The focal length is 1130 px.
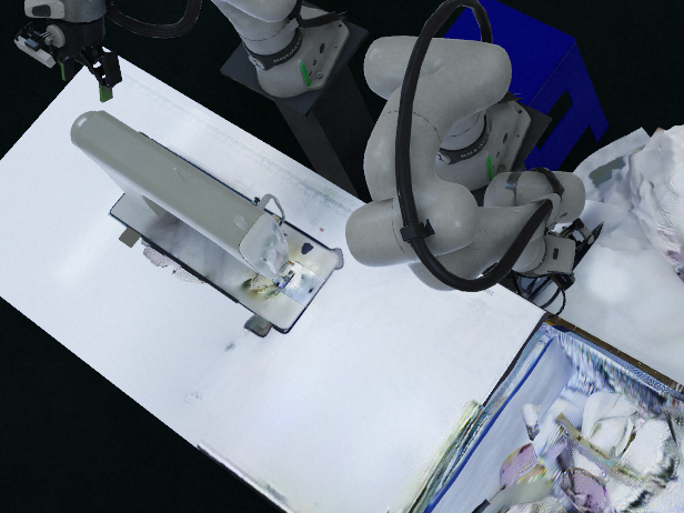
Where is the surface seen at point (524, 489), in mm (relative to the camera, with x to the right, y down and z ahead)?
(329, 418, 2051)

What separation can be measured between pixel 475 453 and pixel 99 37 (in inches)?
38.70

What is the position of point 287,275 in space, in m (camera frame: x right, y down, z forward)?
(-0.106, 0.037, 2.213)

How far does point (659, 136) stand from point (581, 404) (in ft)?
2.18

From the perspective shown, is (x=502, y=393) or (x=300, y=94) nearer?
(x=502, y=393)

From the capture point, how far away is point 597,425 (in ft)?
6.58

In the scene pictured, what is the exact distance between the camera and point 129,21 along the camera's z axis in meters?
1.96

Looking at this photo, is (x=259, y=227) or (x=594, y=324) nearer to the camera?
(x=259, y=227)

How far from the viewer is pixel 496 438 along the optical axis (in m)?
2.06

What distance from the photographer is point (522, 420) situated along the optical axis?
2089mm

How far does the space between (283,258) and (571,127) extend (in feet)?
3.43

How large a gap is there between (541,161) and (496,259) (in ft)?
3.18

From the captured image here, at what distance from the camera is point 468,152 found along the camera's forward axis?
6.826 ft

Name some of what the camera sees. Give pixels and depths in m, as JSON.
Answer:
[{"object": "sewing machine", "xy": [221, 253], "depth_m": 2.278}]

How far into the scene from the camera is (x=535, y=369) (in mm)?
2074

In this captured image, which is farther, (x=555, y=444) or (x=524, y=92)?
(x=524, y=92)

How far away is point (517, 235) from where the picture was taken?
6.022ft

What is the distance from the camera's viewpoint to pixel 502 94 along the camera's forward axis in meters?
1.88
